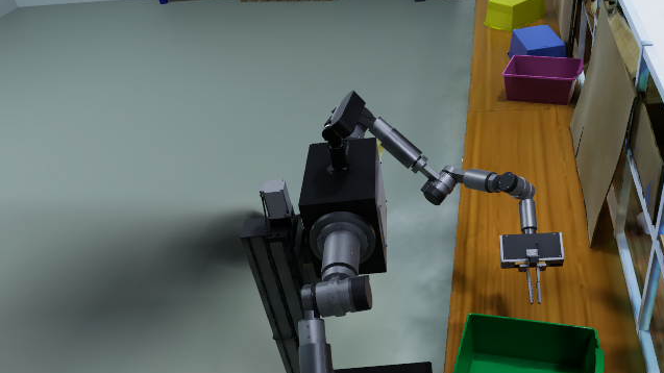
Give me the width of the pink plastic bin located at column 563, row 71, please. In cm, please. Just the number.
31
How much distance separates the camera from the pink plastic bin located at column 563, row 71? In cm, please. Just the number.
288
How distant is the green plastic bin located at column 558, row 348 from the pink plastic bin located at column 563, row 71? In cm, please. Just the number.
173
